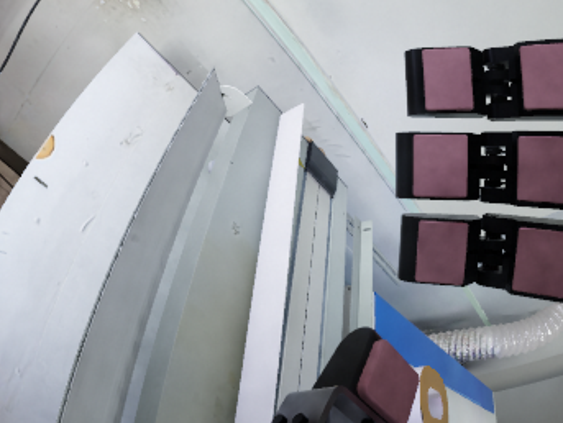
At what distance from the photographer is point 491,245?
0.13 m

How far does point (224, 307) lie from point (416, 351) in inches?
29.65

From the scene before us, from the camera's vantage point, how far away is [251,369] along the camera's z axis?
0.38 m

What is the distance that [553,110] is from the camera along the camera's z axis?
102 mm

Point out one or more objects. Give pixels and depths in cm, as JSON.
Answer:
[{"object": "grey machine", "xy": [191, 377], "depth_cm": 34.1}]

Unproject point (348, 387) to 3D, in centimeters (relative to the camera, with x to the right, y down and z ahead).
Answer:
(1.7, 4.7, 9.2)

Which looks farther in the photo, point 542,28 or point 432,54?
point 542,28

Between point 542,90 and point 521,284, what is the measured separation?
70 mm

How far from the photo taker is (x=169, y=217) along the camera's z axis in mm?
433

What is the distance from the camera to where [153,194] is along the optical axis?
398mm

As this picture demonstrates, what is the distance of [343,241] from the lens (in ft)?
2.28

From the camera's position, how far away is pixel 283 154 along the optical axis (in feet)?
1.91

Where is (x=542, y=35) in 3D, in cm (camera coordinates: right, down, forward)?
(53.8, -37.3, 59.5)

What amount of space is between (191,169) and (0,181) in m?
1.11

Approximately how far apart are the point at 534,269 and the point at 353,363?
0.07 meters

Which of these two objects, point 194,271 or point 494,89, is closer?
point 494,89

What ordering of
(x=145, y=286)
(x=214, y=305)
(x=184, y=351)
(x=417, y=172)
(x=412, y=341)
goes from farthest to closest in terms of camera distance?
(x=412, y=341) → (x=214, y=305) → (x=145, y=286) → (x=184, y=351) → (x=417, y=172)

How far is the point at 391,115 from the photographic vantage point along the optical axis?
83.3 centimetres
